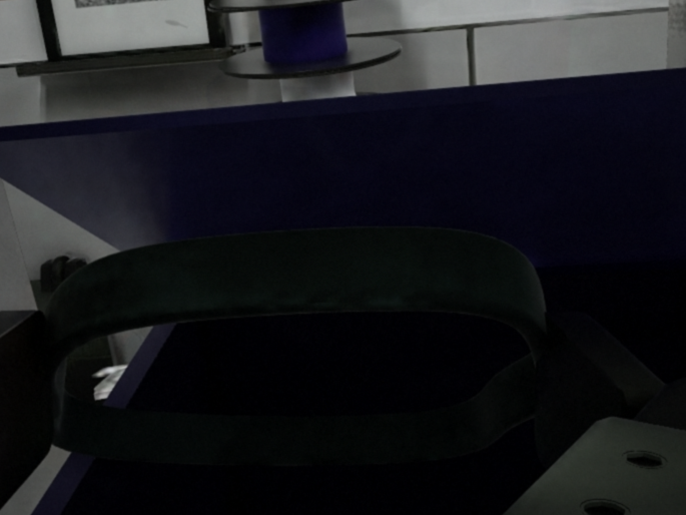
Query: Checking: how far is the filament spool seen at (296, 46) from my camera right now, in cm? Roughly is fine. Return JSON.
Result: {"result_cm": 94}
Query: which of the surface at (20, 355) and the surface at (224, 183) does the camera see from farther away
Return JSON.
Result: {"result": "surface at (224, 183)"}
Query: Give the depth of the surface at (346, 448) relative to the camera. Measure in cm. Roughly is fine. Return JSON.
Result: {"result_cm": 20}
Query: The filament spool seen at (296, 46) to the surface at (232, 300), how far, in cm? Roughly is fine. Return JSON.
Result: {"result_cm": 86}
Query: Distance from the surface at (224, 183) to the surface at (283, 85), in cm? Roughly is fine. Return JSON.
Result: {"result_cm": 81}
Query: Along the camera's viewing axis, how much farther is the surface at (180, 15) than the surface at (608, 218), in cm? Roughly is fine. Return JSON.
Result: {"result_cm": 94}
Query: What distance separates the surface at (232, 300) from the camera, in cm? Roughly is fine. Return JSON.
Result: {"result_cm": 11}
